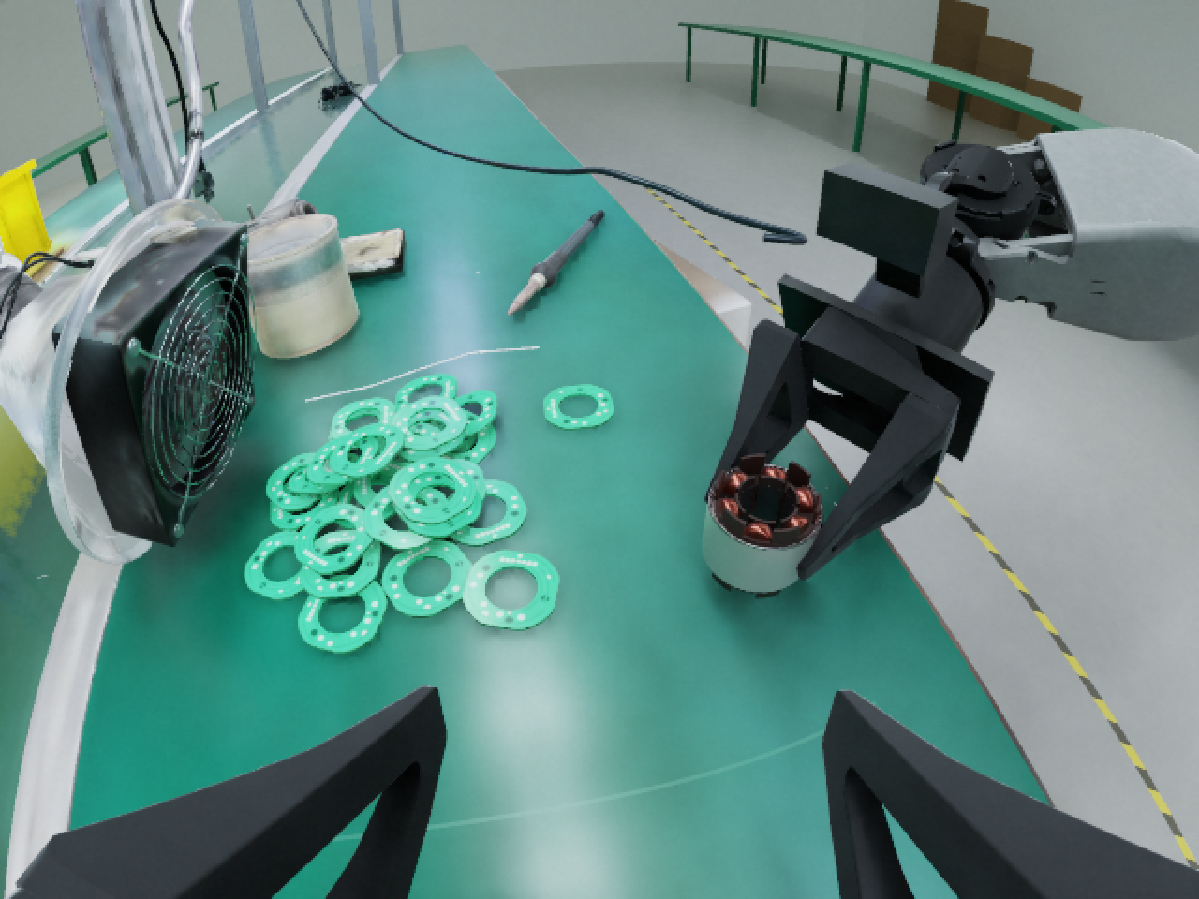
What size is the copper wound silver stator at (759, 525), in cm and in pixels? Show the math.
True span ≈ 5.0 cm
Opposite edges: (741, 590), (777, 466)
Apparent span = √((777 − 741)² + (590 − 466)²) = 129 px
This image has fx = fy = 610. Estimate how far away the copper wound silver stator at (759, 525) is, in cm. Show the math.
Distance from the camera = focal length × true span ÷ apparent span = 610 × 5.0 ÷ 129 = 23.6 cm
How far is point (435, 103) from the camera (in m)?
1.278
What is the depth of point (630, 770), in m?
0.200
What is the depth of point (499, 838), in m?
0.180
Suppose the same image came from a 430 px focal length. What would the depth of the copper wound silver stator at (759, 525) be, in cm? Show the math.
Distance from the camera = focal length × true span ÷ apparent span = 430 × 5.0 ÷ 129 = 16.7 cm
